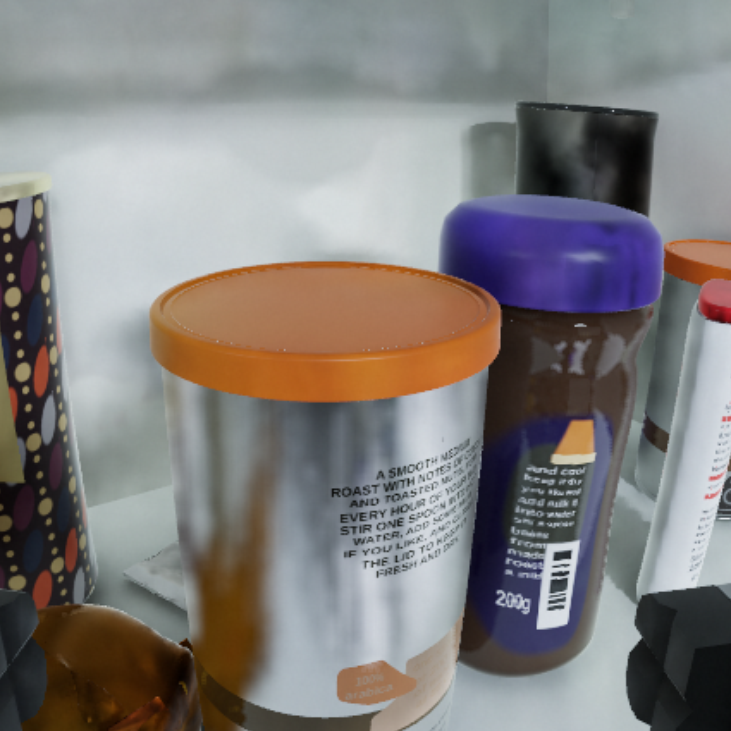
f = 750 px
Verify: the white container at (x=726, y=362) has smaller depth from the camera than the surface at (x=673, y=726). no
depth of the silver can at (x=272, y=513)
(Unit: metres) 0.140 metres
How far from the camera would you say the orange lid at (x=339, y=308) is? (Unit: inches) 6.2 inches
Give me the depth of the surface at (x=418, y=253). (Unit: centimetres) 39.4 centimetres
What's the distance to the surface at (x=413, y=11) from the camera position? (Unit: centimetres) 34.7 centimetres
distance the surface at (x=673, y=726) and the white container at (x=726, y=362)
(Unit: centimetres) 16.7 centimetres
